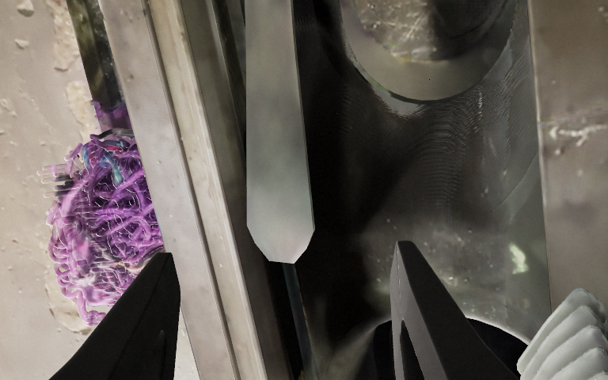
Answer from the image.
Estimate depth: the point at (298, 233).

Approximately 136 mm.

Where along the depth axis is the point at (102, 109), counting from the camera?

Approximately 908 mm.

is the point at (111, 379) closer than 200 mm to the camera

Yep.

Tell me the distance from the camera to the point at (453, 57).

Approximately 753 mm.

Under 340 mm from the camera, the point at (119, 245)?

Nope.

